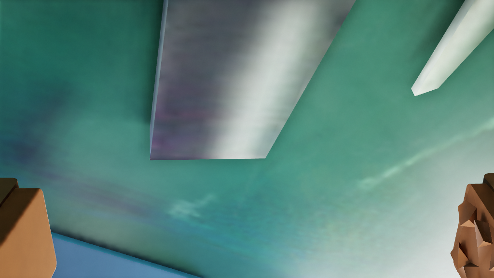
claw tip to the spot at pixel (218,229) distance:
102 millimeters.
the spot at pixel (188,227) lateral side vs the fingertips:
Left.
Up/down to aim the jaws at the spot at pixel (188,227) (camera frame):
Down.
